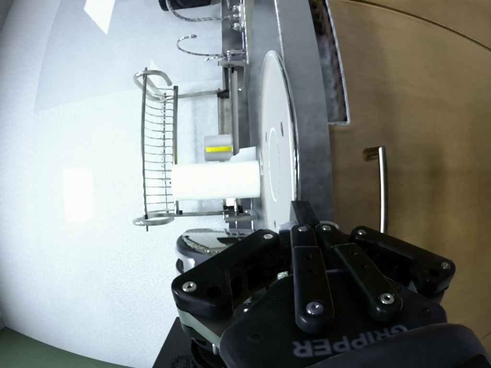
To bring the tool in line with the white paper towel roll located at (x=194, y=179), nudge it left.
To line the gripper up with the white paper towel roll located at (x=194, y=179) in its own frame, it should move 15.4 centimeters left and 8.7 centimeters down.
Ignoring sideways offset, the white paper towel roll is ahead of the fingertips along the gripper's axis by 33.2 centimeters.
